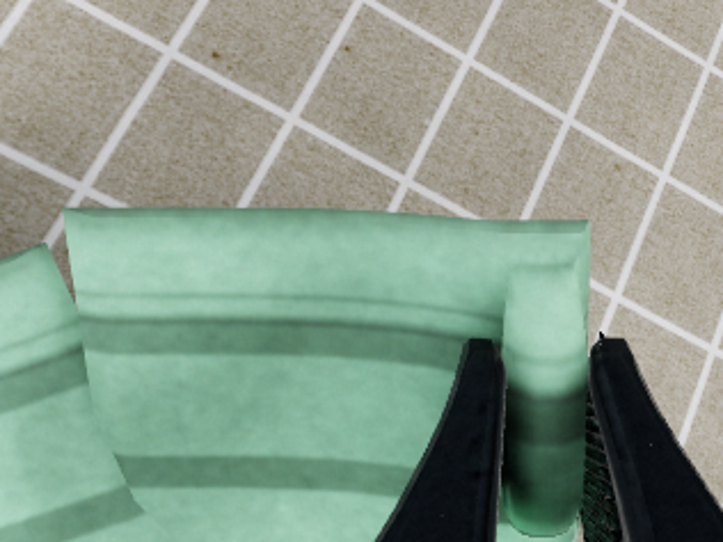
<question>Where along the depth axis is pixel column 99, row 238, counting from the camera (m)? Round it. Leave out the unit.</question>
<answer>0.15</answer>
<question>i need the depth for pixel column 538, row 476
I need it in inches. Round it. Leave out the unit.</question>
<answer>5</answer>
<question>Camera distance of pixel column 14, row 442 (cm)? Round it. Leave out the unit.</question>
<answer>17</answer>
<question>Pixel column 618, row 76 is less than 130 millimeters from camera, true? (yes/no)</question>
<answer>No</answer>
